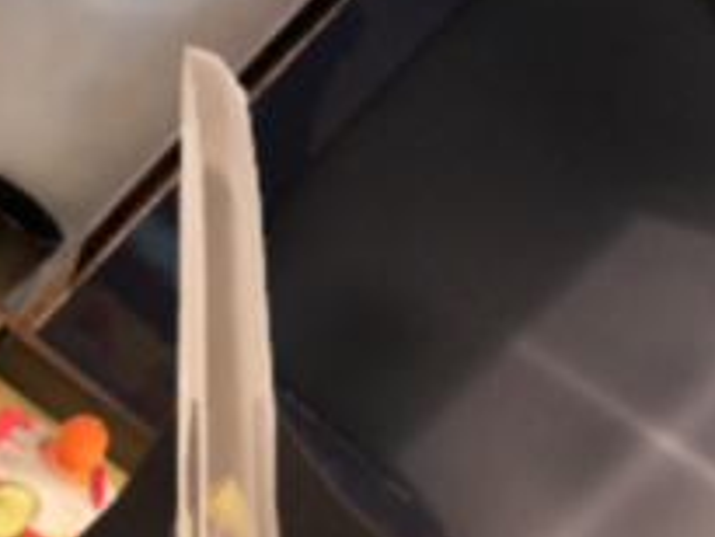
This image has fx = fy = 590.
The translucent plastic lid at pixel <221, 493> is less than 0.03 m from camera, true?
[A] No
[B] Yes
A

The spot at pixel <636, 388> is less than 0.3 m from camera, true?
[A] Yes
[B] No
B

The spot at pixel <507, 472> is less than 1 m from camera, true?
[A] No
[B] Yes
B

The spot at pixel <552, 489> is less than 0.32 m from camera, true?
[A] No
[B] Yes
A

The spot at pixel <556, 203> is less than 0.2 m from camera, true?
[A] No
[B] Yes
A

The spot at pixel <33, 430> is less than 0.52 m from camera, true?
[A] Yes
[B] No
A

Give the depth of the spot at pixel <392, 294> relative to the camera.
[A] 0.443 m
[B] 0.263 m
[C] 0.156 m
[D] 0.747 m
A

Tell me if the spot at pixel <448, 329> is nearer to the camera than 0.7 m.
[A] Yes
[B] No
A

